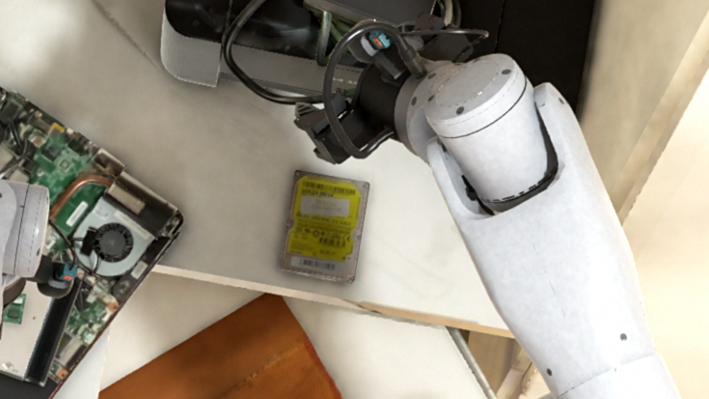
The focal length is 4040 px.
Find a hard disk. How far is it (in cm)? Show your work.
Pixel: (338, 221)
Endpoints: (316, 277), (332, 175)
Size in the image = √((332 − 316)² + (277 − 175)²) = 103 px
Physical size ≈ 9.6 cm
Depth = focal length × physical size / size in the image = 4040 × 9.6 / 103 = 376.5 cm
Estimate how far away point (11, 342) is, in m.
3.613
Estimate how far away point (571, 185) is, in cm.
289.3
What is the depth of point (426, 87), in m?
2.985
